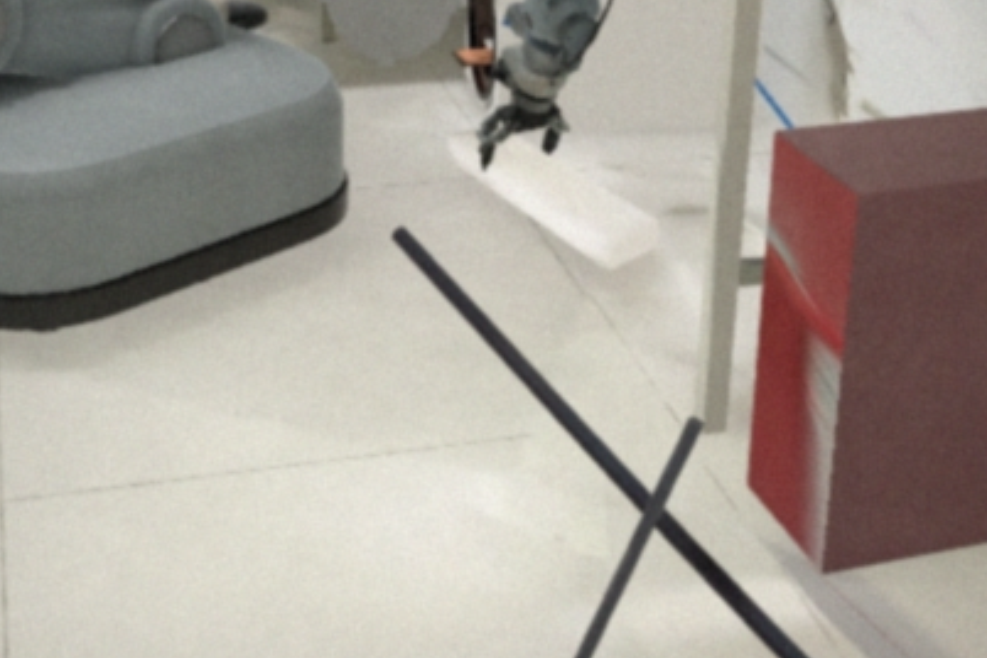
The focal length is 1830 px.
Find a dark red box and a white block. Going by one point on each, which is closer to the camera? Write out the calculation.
Dark red box: pixel (899, 332), depth ~ 173.4 cm
White block: pixel (526, 178), depth ~ 254.5 cm
Depths: 173.4 < 254.5
Closer: dark red box
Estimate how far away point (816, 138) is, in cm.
179.5
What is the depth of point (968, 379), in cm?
178.2
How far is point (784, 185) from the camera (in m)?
1.805
